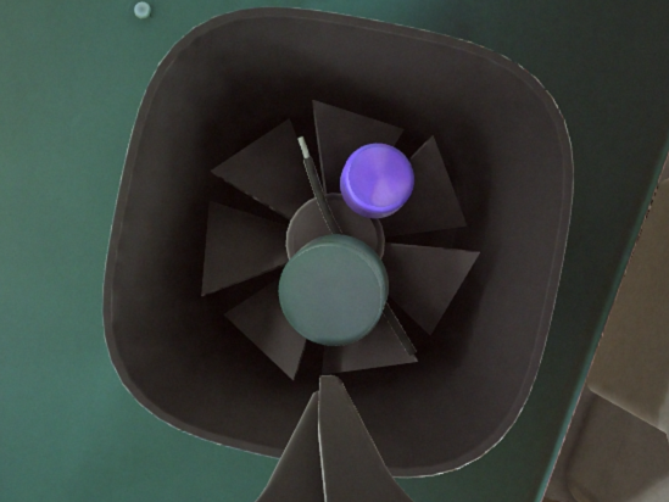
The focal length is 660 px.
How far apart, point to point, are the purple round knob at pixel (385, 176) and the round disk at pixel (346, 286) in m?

0.043

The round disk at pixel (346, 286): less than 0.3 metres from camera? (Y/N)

Y

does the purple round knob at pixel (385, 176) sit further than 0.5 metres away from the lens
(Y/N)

N

